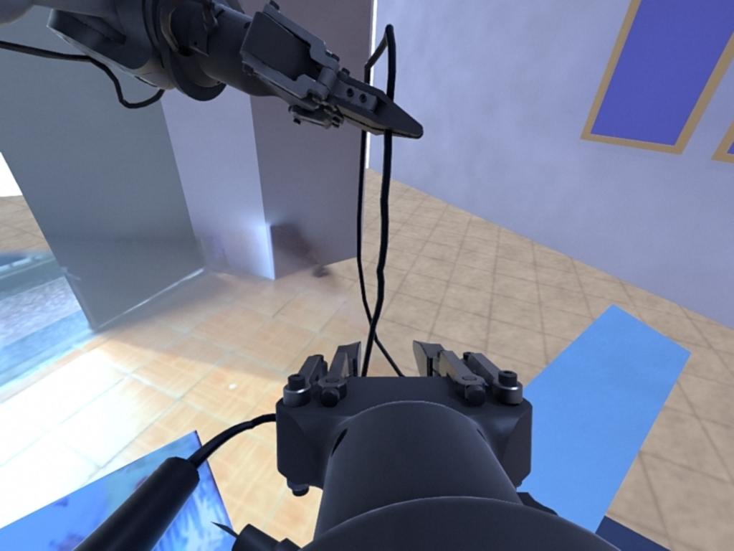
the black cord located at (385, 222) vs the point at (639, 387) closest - The black cord located at (385, 222).
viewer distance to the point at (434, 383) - 13.2 cm.
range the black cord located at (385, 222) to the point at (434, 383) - 13.4 cm.
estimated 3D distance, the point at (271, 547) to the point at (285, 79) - 23.1 cm.
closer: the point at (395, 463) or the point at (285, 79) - The point at (395, 463).
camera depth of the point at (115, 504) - 19.0 cm.
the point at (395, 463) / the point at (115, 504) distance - 22.5 cm.
